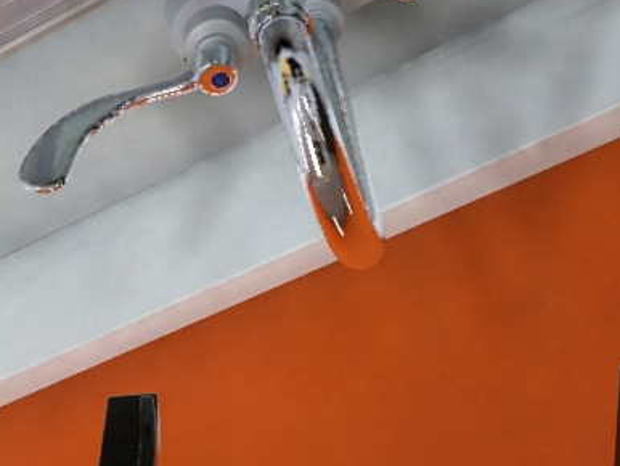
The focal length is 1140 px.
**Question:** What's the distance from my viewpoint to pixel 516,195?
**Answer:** 56.5 cm

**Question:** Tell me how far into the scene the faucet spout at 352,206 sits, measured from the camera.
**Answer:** 38.3 cm

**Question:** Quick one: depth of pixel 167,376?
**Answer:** 59.4 cm

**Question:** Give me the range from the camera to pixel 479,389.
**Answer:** 50.0 cm

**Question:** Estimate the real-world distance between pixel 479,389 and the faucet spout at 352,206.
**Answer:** 15.3 cm

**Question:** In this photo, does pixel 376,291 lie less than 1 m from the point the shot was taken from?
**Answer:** yes

